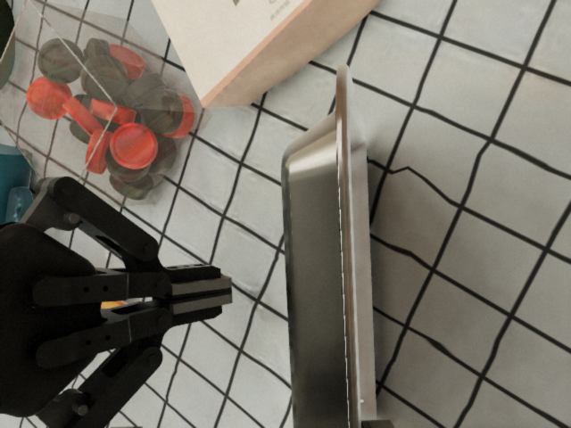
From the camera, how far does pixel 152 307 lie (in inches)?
12.74

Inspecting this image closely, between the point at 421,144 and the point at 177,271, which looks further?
the point at 421,144

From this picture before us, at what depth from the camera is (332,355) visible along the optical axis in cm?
14.3

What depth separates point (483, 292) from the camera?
1.119ft

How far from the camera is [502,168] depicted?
1.086 feet

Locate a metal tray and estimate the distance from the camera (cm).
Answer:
(317, 365), 14.6 cm

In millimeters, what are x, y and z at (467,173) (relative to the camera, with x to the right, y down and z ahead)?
(94, -21, 342)

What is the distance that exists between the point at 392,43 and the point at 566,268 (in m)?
0.149

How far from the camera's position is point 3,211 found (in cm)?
54.1

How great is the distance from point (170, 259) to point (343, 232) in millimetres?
353

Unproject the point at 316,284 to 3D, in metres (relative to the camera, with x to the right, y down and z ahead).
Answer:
(0.007, 0.015, 0.144)

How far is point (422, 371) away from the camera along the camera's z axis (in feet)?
1.194

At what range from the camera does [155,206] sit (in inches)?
18.71

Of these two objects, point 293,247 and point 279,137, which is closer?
point 293,247

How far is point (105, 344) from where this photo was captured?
298 millimetres

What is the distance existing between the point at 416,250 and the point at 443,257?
1.6 centimetres

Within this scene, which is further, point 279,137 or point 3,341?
point 279,137

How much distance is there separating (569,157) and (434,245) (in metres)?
0.082
